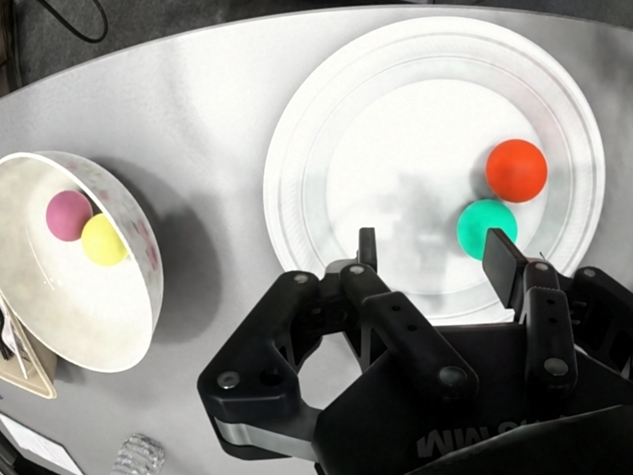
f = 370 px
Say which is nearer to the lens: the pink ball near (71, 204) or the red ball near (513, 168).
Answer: the red ball
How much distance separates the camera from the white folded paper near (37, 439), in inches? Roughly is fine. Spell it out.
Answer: twenty-one inches
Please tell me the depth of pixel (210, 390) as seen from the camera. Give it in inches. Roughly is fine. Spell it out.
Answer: three inches
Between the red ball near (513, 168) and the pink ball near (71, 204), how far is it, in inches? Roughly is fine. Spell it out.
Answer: twelve inches
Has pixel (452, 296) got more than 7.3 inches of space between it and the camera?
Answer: yes
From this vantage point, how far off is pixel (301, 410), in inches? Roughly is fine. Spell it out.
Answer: three inches
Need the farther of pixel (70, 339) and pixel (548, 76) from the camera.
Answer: pixel (70, 339)
